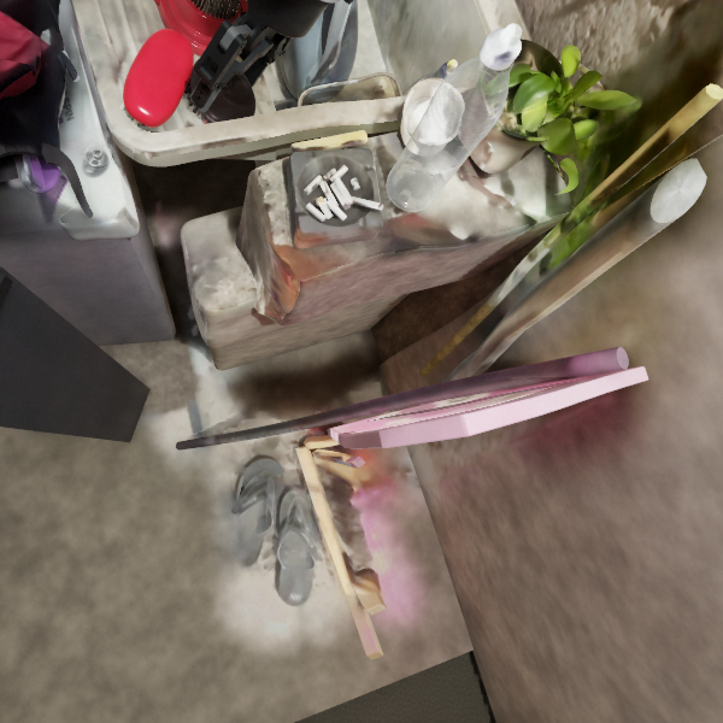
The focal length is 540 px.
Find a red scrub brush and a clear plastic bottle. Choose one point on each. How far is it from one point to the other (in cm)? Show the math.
Red scrub brush: at (158, 87), depth ≈ 55.1 cm
Clear plastic bottle: at (415, 186), depth ≈ 54.3 cm
Gap in the image plane ≈ 28.0 cm
Depth gap = 55.1 − 54.3 = 0.8 cm
Distance = √(gap in the image plane² + depth gap²) = √(28.0² + 0.8²) = 28.0 cm
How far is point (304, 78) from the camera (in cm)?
80.7
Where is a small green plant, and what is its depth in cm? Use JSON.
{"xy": [548, 86], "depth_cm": 51.0}
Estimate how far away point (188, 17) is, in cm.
61.1
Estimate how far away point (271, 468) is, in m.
1.37
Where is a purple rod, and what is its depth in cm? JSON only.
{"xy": [553, 372], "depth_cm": 52.6}
